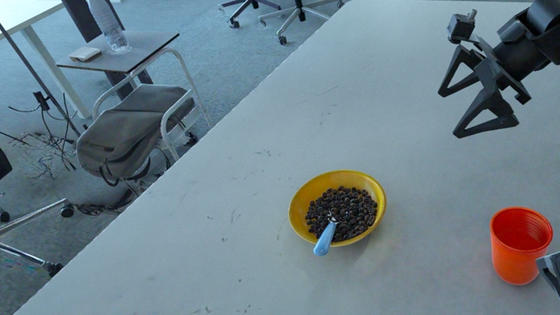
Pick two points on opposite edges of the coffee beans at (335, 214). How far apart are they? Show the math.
Real size: about 11.3 cm
Edges: (306, 222), (377, 204)
Size in pixels = sqrt((377 - 306)^2 + (222 - 204)^2) = 73 px
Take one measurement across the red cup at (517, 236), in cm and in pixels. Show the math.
Real size: about 9.7 cm
Edges: (502, 278), (529, 208)
Size in pixels = sqrt((529 - 502)^2 + (278 - 208)^2) = 75 px
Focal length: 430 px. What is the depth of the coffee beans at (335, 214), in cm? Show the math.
Distance = focal length * real size / size in pixels = 430 * 11.3 / 73 = 66.6 cm
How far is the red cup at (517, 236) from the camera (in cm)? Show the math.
Distance = focal length * real size / size in pixels = 430 * 9.7 / 75 = 55.6 cm
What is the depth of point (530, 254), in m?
0.495
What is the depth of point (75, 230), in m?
1.898
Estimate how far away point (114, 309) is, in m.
0.650
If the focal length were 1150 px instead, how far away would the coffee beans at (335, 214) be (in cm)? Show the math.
Distance = focal length * real size / size in pixels = 1150 * 11.3 / 73 = 178.0 cm
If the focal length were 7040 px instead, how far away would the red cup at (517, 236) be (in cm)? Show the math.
Distance = focal length * real size / size in pixels = 7040 * 9.7 / 75 = 910.5 cm
